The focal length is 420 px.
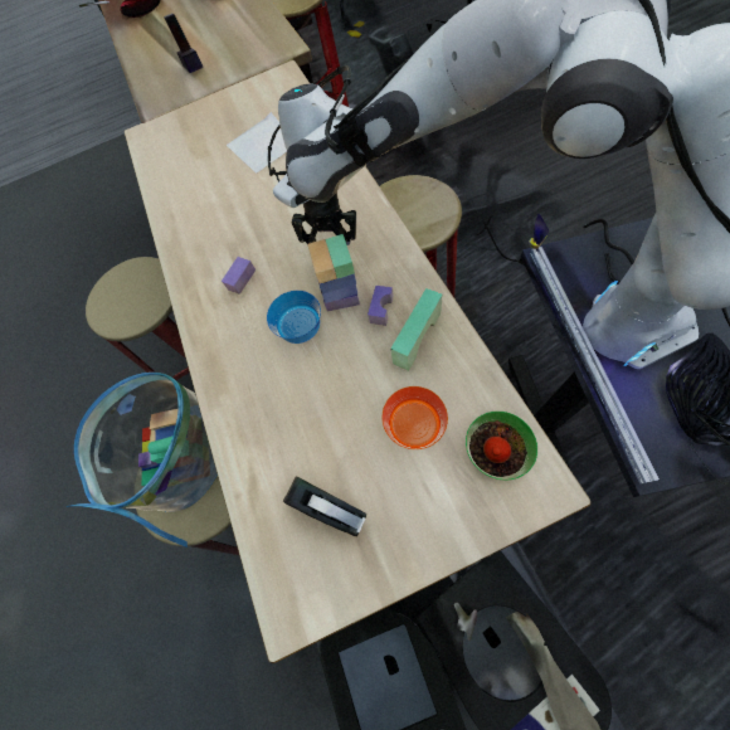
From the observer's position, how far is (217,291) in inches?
39.32

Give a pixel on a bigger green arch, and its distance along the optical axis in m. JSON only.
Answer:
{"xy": [427, 305], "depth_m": 0.831}

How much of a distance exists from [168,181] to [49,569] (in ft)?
5.576

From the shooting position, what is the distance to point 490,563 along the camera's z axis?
112.9cm

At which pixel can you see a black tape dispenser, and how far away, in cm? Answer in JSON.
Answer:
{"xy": [353, 516], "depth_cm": 70.3}

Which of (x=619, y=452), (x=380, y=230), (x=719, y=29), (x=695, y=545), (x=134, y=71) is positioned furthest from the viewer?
(x=695, y=545)

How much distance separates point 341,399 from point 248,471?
0.229 meters

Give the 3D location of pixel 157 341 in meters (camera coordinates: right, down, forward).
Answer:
(-1.088, -0.126, 2.161)

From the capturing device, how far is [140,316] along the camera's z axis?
1384 millimetres

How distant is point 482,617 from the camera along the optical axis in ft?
4.148

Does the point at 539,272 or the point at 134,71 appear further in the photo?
the point at 134,71

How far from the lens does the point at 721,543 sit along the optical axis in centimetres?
153.6

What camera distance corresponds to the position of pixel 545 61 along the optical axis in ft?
1.496

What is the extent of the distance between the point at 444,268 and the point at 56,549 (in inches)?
86.15

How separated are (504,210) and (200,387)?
192.7 centimetres

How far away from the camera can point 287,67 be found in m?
1.322

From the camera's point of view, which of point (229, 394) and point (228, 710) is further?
point (228, 710)

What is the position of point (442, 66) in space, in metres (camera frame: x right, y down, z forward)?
(0.092, -0.357, 0.491)

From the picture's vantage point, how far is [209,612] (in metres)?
1.633

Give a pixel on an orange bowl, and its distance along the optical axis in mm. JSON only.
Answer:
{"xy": [422, 426], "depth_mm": 811}
